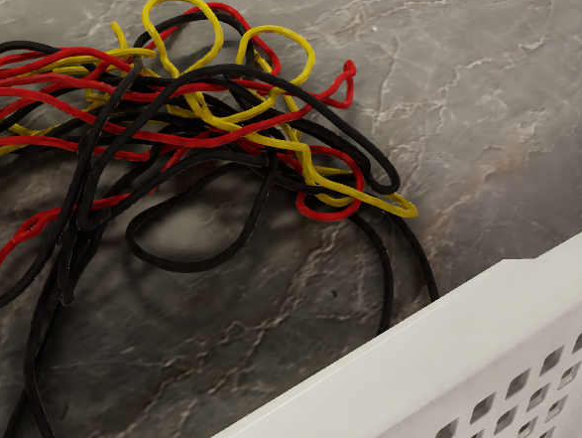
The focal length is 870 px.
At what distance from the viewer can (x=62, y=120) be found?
0.316 m

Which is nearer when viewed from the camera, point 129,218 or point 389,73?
point 129,218

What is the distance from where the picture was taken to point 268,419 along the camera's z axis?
0.153 meters

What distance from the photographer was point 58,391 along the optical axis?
260 millimetres

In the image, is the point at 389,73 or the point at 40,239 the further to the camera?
the point at 389,73

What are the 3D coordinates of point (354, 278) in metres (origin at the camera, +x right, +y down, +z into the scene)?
(0.022, 0.020, 0.298)

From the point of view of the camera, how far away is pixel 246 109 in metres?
0.300

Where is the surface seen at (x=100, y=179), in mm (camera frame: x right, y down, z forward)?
(-66, -14, 304)

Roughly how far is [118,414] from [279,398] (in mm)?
116

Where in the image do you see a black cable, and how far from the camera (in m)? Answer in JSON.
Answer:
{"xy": [62, 219], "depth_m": 0.256}

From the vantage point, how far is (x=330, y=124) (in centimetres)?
33.4

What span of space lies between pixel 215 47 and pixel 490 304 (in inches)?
6.90

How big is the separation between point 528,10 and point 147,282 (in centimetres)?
21.8

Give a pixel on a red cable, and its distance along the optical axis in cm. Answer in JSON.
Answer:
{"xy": [3, 83], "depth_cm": 28.7}

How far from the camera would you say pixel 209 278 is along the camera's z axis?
289 millimetres

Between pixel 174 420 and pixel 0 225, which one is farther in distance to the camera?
pixel 0 225

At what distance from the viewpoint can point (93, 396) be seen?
0.854 feet

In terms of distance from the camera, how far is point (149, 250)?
0.291m

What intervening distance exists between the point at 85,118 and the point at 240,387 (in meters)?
0.097
